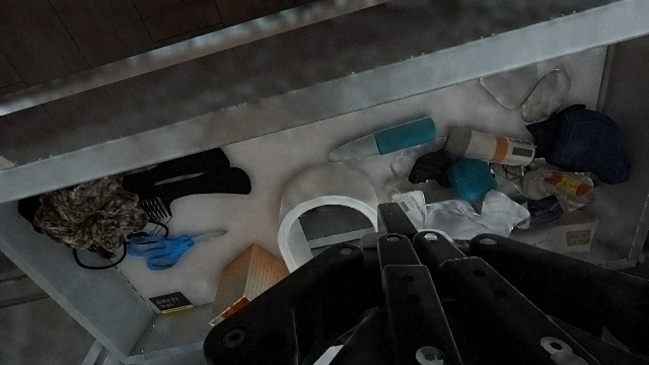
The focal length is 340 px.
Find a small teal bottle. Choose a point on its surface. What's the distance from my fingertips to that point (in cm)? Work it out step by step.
Where the fingertips would meet: pixel (386, 220), depth ~ 16.7 cm
Small teal bottle: pixel (383, 141), depth ~ 35.8 cm
Ahead = object depth - fingertip depth = 35.8 - 16.7 = 19.1 cm
Right of the fingertips ~ 3.2 cm
Down from the fingertips ~ -6.2 cm
Distance = sqrt(ahead**2 + right**2 + down**2) = sqrt(19.1**2 + 3.2**2 + (-6.2)**2) = 20.3 cm
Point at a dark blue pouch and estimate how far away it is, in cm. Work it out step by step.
Pixel: (584, 135)
Opposite edges: (585, 172), (605, 114)
Apparent size = sqrt((605 - 585)**2 + (172 - 114)**2) = 61 px
True size ~ 6.2 cm
Distance = focal length * true size / apparent size = 340 * 6.2 / 61 = 34.6 cm
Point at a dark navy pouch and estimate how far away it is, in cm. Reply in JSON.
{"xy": [542, 138], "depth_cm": 37.0}
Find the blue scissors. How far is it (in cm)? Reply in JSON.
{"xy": [171, 245], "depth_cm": 44.9}
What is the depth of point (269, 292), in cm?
9.6
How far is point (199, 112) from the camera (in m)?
0.174
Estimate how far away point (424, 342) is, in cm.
6.9
